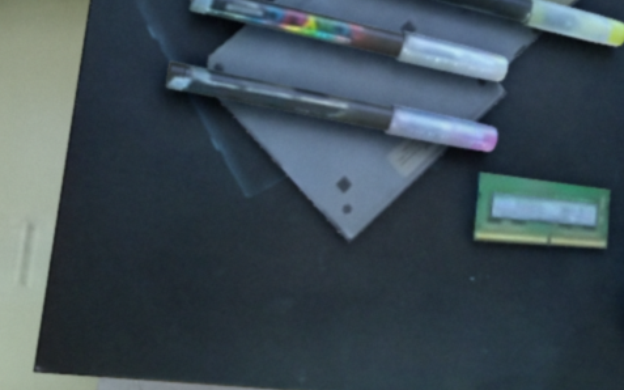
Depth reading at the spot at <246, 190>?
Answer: 13.7in.
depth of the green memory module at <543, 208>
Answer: 14.7in.
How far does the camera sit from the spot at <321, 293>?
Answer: 14.1in.
